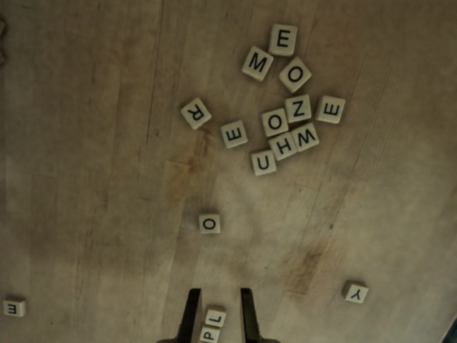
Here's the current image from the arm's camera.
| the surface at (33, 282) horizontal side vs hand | left |
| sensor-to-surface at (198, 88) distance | 13.7 cm |
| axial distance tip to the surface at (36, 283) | 5.8 cm |
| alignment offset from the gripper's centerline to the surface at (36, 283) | 19.6 cm to the left, 4.5 cm down |
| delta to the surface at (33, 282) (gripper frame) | 19.8 cm to the left, 4.4 cm down, 5.8 cm forward |
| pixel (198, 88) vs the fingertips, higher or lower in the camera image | higher |
